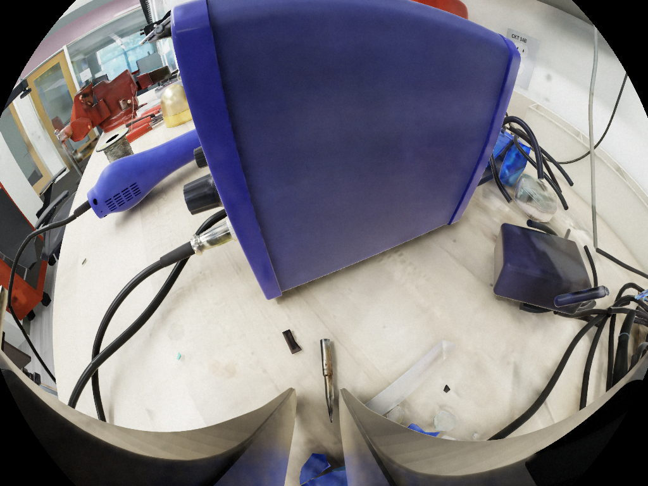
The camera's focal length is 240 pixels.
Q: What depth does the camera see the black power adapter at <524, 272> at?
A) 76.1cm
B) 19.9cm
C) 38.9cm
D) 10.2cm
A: D
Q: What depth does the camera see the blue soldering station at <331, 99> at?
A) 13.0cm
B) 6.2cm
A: B
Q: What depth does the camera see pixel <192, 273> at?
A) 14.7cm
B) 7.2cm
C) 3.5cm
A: A
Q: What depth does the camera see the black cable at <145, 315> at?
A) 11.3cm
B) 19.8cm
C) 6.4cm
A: A
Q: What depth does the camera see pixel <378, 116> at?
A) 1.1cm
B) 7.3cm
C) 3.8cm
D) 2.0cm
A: B
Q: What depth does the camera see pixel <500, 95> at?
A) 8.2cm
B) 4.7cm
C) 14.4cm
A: A
